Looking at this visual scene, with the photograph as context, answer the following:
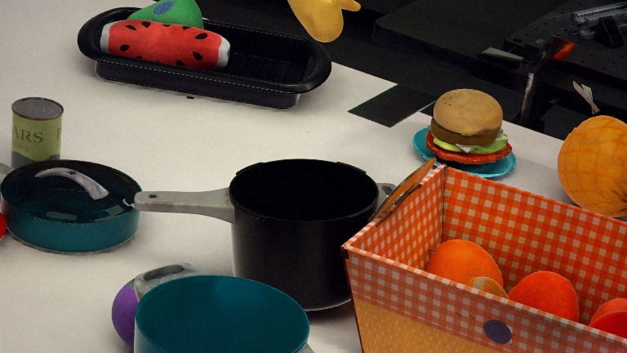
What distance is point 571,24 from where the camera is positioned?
5.491 feet

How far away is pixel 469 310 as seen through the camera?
101.2 centimetres

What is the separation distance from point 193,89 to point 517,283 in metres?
0.452

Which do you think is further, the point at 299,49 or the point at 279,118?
the point at 299,49

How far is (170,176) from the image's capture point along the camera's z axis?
4.328 feet

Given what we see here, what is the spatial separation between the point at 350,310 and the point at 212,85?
39.7cm

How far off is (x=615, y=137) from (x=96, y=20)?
55.4cm

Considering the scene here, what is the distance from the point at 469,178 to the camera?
3.847ft

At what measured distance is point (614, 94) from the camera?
1537mm

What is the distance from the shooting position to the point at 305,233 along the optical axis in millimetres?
1086

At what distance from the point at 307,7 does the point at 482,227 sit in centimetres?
32.0

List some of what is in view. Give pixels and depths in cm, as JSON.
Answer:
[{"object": "teal pan", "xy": [81, 234], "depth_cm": 116.3}, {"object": "black tray", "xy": [242, 72], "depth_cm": 154.9}, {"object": "toy hamburger", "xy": [462, 131], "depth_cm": 138.3}]

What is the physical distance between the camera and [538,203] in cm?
115.1

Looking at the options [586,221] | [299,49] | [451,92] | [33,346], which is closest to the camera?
[33,346]

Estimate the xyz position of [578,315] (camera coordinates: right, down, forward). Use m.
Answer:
(0.201, 0.105, 1.134)

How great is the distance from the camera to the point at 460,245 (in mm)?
1147

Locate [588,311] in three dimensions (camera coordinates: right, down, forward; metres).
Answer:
(0.211, 0.104, 1.146)

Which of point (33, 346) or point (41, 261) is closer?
point (33, 346)
